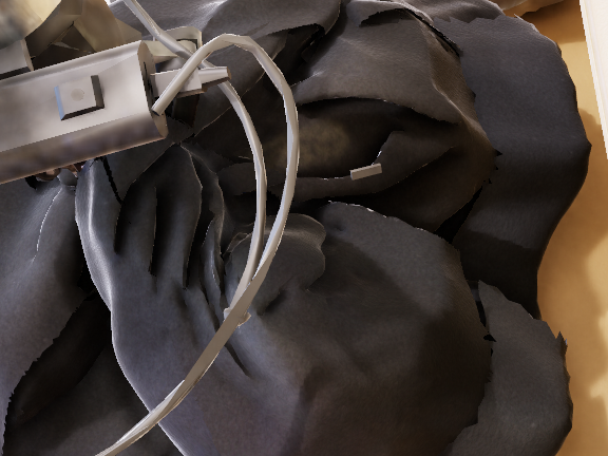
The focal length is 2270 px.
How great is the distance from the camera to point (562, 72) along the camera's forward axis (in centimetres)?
131.4

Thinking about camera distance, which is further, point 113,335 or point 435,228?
point 435,228

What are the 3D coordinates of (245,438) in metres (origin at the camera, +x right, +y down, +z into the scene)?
(-0.029, 0.104, 1.121)

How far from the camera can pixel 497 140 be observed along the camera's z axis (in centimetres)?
125.4

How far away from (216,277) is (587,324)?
0.963 feet

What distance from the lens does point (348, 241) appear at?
45.90 inches

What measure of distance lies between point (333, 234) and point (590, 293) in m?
0.21

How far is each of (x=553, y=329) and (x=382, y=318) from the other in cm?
20.3

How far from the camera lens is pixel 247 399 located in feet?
3.66

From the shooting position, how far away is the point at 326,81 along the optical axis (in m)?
1.19

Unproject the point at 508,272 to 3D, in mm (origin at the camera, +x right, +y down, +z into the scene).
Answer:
(114, 25, 1268)

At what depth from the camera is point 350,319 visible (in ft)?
3.66

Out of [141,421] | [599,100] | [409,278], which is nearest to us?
[141,421]

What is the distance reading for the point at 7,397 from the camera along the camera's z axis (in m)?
1.19

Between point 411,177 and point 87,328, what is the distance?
7.53 inches

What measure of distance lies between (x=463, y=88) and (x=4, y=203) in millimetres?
262

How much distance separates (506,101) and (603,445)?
0.20 meters

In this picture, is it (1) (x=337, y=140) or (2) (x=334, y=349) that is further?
(1) (x=337, y=140)

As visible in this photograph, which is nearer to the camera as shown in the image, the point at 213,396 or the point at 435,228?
the point at 213,396

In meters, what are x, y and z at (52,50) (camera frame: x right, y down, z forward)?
(-0.116, -0.082, 1.043)

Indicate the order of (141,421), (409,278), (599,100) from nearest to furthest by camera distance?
(141,421) < (599,100) < (409,278)

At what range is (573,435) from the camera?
126.3 centimetres

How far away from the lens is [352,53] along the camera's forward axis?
1203 millimetres
